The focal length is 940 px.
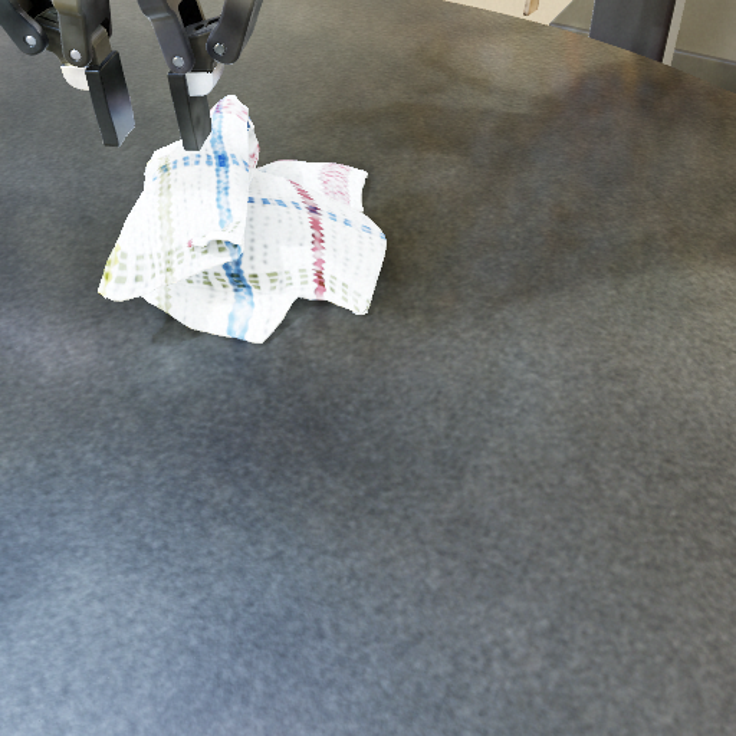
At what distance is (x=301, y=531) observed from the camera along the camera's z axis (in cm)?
35.1

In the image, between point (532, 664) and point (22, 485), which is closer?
point (532, 664)

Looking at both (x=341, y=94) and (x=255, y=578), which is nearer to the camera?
(x=255, y=578)

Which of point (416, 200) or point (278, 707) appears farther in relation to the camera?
point (416, 200)

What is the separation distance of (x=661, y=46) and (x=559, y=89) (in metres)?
0.298

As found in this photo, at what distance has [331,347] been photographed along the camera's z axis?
42.7cm

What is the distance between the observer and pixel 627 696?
301mm

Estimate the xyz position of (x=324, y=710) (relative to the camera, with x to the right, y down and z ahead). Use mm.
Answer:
(-14, 109, 299)

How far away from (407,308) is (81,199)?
0.669 feet

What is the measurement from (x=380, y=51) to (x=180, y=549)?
0.432 m

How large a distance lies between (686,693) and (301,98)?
43.8cm

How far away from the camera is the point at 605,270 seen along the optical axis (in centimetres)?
46.6

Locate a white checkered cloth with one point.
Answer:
[282, 235]

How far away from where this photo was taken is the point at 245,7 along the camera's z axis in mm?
363

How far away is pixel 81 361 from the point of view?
423 millimetres

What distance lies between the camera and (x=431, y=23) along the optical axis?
0.691m

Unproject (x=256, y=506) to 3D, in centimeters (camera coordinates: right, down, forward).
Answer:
(-4.3, 5.3, 36.0)

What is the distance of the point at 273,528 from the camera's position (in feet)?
1.155
